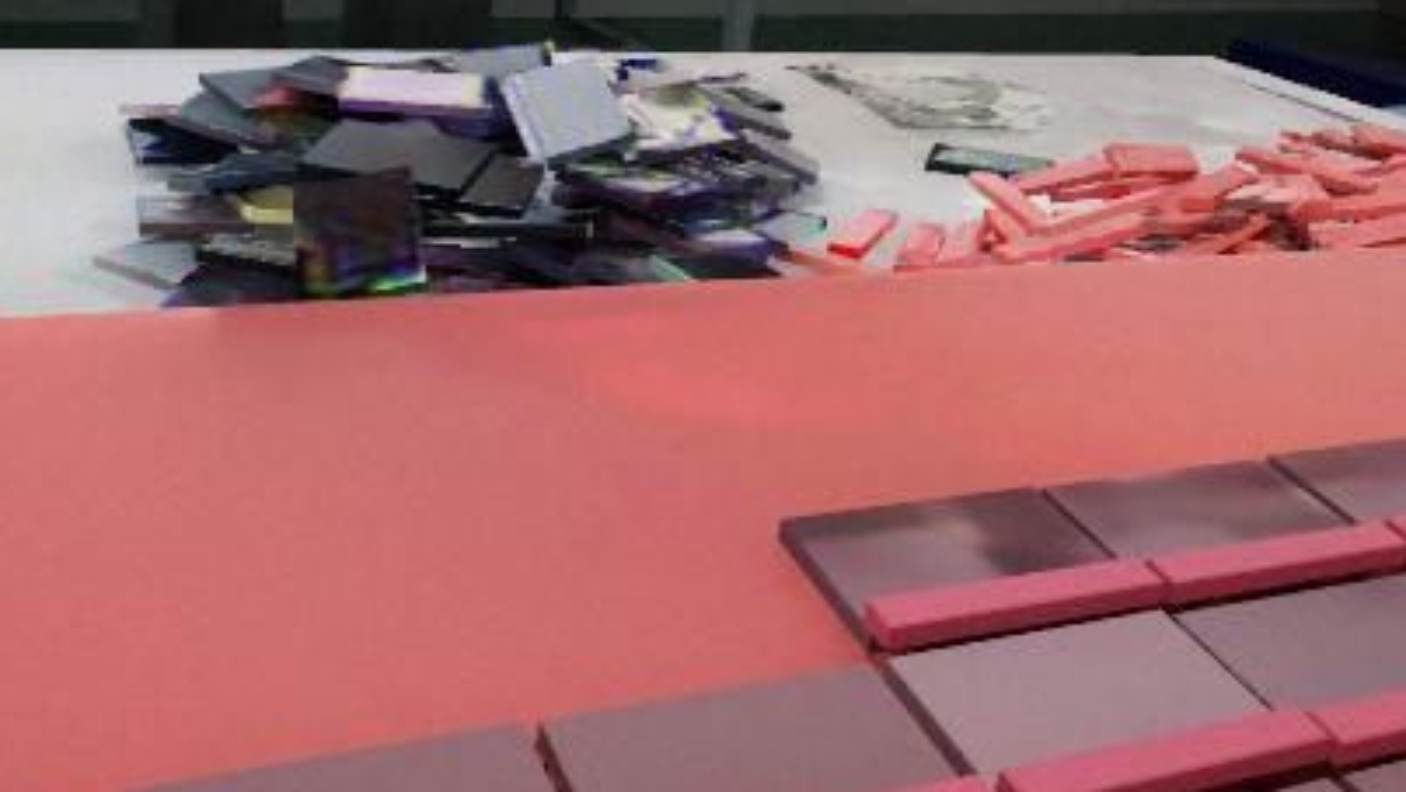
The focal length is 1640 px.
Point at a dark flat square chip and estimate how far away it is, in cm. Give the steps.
Position in the image: (326, 158)
Edge pixels: (314, 145), (484, 173)
Apparent size = sqrt((484 - 314)^2 + (173 - 145)^2) = 172 px
Real size ≈ 3.1 cm
Distance = focal length * real size / apparent size = 1640 * 3.1 / 172 = 29.6 cm
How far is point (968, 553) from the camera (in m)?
0.160
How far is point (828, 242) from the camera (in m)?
0.329
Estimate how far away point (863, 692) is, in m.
0.138
